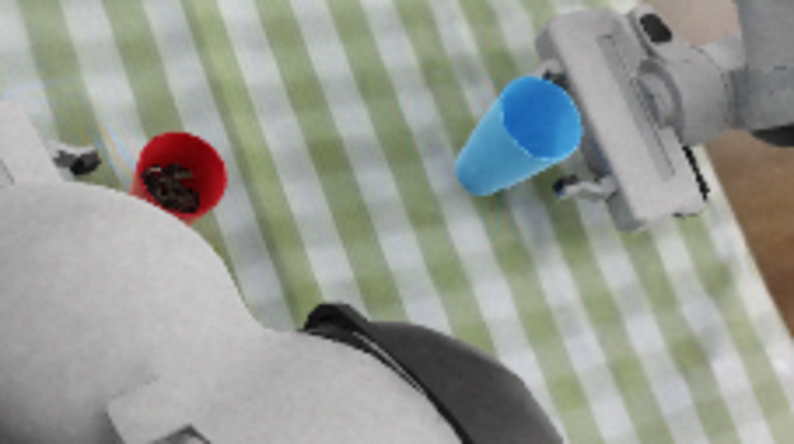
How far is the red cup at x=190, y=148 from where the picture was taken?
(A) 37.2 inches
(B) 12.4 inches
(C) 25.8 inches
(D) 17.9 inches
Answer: (A) 37.2 inches
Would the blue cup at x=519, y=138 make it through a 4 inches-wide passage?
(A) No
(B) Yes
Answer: (B) Yes
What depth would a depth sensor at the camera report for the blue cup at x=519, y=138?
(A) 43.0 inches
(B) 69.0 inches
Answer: (A) 43.0 inches
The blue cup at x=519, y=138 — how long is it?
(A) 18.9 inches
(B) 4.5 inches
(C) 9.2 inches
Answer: (B) 4.5 inches
